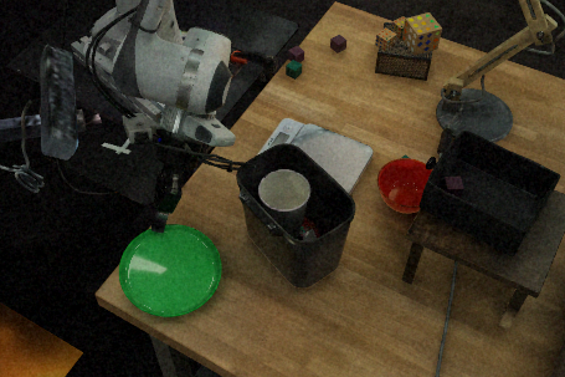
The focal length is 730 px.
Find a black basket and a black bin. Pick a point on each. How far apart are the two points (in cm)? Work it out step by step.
Black basket: pixel (486, 176), depth: about 117.4 cm
Black bin: pixel (320, 253), depth: about 114.7 cm
Offset in the image plane: about 29.7 cm
Depth offset = 117.4 - 114.7 = 2.7 cm
Distance = sqrt(offset in the image plane^2 + depth offset^2) = sqrt(29.7^2 + 2.7^2) = 29.8 cm
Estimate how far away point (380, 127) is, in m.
1.46
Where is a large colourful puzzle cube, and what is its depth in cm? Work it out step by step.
Position in the image: (429, 36)
Edge pixels: (402, 39), (441, 28)
Size in the image = sqrt((441 - 402)^2 + (39 - 28)^2) = 41 px
Real size: about 8.5 cm
Distance from the camera = focal length * real size / size in the image = 730 * 8.5 / 41 = 151.3 cm
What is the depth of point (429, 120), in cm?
146.4
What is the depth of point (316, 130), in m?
1.42
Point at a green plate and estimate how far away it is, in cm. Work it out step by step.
Position in the image: (168, 289)
Edge pixels: (119, 270), (222, 270)
Size in the image = 222 - 119 = 103 px
Real size: about 17.6 cm
Distance from the camera = focal length * real size / size in the image = 730 * 17.6 / 103 = 124.7 cm
